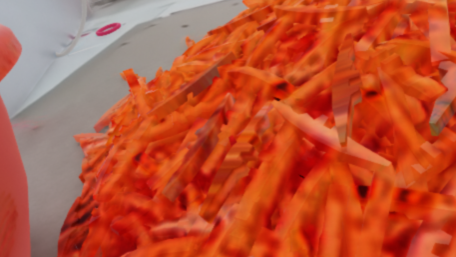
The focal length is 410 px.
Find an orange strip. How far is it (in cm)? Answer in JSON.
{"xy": [206, 148], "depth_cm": 15.2}
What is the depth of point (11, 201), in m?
0.13
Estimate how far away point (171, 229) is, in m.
0.15
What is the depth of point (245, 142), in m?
0.14
